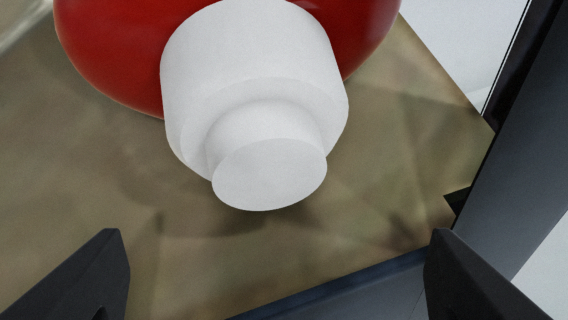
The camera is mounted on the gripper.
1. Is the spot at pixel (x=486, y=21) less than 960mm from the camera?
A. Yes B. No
A
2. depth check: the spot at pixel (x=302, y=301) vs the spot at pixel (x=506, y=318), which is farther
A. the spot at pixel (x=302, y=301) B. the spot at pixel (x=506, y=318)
A
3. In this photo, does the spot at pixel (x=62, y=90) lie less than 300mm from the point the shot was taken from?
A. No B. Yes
B
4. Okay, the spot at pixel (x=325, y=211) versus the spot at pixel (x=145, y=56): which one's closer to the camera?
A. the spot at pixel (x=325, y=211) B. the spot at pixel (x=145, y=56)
B
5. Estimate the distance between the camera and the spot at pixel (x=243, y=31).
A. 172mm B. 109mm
B
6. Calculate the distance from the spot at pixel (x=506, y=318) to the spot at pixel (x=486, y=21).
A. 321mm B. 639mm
B
